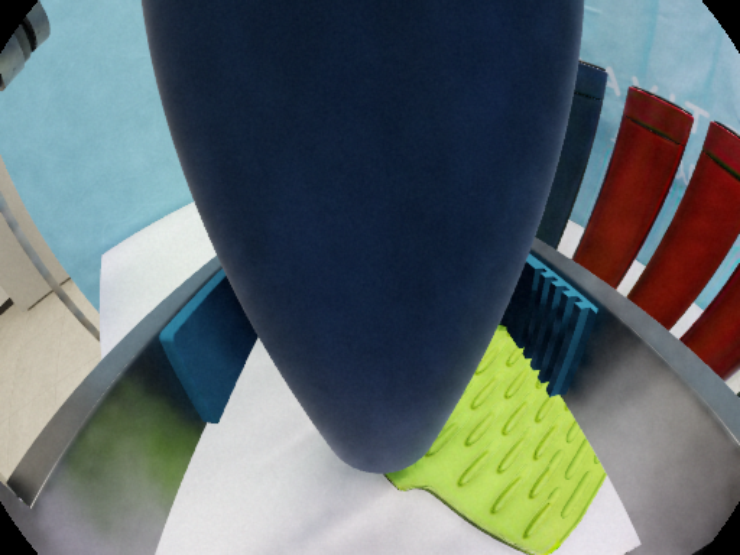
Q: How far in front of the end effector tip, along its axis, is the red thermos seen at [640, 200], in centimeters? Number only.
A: 9.3
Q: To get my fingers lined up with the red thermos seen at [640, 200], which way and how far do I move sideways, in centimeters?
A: 21.8 to the right
